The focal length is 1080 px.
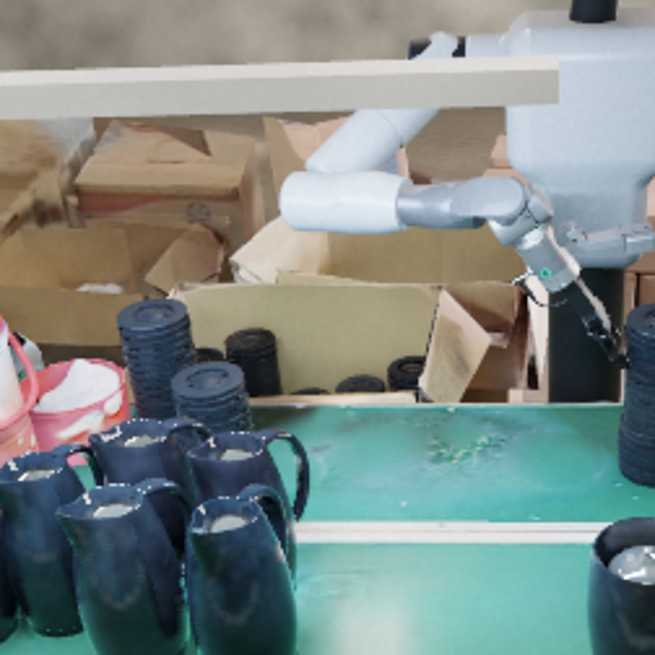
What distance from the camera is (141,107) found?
0.968 metres

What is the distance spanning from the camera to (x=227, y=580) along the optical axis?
3.985 ft

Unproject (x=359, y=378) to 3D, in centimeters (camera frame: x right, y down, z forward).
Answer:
(7.5, 11.5, 246.0)

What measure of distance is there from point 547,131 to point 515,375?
104.2cm

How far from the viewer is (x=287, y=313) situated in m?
2.454

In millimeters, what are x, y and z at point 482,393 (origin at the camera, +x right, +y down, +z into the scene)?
(381, 163, 2640)

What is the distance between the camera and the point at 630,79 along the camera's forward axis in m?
1.533

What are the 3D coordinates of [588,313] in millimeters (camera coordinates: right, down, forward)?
(364, -21, 1483)

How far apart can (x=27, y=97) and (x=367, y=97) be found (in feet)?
0.976

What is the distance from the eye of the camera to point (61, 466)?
138.8 centimetres

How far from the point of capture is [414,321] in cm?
238.0

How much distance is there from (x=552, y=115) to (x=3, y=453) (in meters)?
0.948

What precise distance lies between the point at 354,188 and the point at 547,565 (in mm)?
584

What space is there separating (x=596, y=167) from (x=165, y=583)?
2.827ft

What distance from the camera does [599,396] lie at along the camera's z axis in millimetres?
1817

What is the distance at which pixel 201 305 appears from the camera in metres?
2.502

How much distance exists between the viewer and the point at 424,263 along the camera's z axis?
2981 mm

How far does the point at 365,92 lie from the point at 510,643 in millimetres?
731
